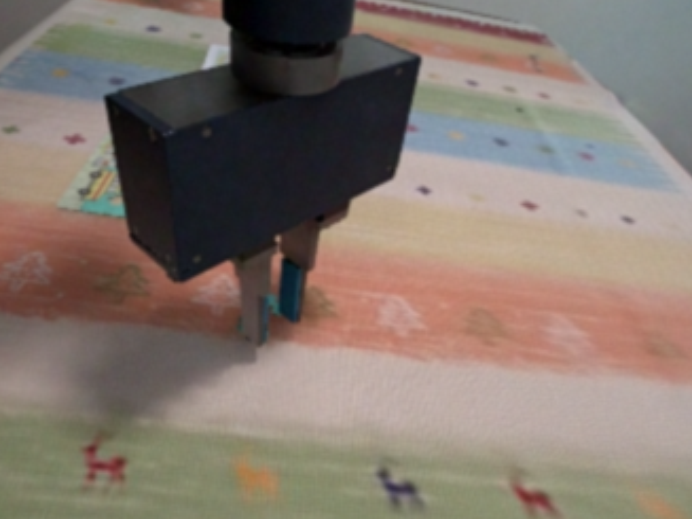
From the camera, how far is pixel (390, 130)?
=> 31.5 cm
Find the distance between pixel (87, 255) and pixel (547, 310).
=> 37.6 cm
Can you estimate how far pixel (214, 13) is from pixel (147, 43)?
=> 18.7 cm
